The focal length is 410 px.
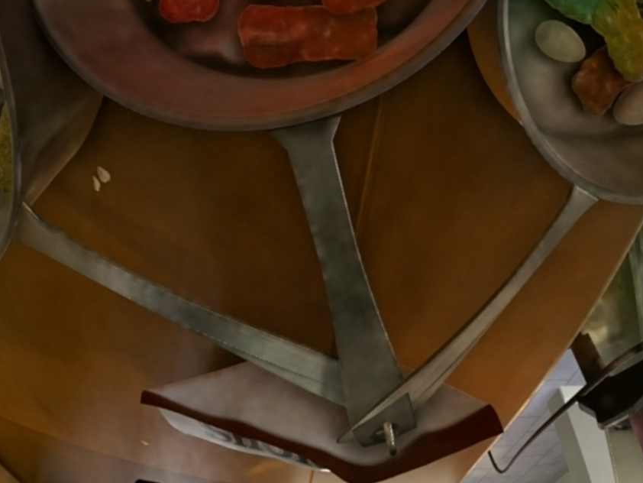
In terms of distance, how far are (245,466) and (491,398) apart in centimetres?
12.6

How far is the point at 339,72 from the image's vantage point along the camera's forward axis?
6.9cm

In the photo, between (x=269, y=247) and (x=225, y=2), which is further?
(x=269, y=247)

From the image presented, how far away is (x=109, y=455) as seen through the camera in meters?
0.200

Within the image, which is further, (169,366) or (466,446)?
(169,366)

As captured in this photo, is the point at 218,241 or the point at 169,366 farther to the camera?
the point at 169,366

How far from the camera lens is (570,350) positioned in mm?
1399

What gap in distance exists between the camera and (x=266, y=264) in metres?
0.108

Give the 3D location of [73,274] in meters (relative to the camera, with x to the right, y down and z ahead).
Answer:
(-0.081, 0.010, 0.116)

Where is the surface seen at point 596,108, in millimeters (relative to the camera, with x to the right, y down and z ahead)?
(58, -29, 70)

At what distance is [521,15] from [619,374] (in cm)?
25.9

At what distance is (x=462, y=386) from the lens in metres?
0.134

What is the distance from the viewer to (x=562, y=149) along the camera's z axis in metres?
0.071

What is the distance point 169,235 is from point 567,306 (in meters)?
0.120

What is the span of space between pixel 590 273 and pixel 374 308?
76 millimetres

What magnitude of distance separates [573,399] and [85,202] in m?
0.302

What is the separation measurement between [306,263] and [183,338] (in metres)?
0.054

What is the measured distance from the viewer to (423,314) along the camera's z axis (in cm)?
11.4

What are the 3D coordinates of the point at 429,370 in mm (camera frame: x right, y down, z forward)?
(22, 27, 80)

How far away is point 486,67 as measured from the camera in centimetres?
6.4

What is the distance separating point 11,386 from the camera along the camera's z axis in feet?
0.555

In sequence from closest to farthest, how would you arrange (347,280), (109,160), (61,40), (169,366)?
(61,40) → (347,280) → (109,160) → (169,366)

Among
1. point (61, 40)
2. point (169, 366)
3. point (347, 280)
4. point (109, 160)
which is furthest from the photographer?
point (169, 366)
